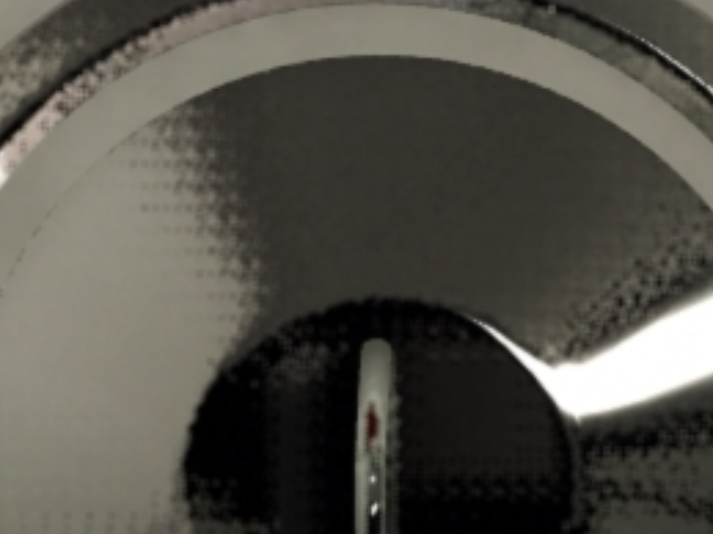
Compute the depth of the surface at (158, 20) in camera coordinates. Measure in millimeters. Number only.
190

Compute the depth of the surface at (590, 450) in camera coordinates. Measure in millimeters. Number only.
193

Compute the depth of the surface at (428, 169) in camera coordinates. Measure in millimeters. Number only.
191

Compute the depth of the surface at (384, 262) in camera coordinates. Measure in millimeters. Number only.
191

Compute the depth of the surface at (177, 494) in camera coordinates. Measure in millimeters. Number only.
196

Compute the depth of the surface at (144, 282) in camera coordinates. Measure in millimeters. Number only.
194

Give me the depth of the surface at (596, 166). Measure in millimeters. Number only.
191

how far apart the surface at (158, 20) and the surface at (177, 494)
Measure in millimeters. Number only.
41

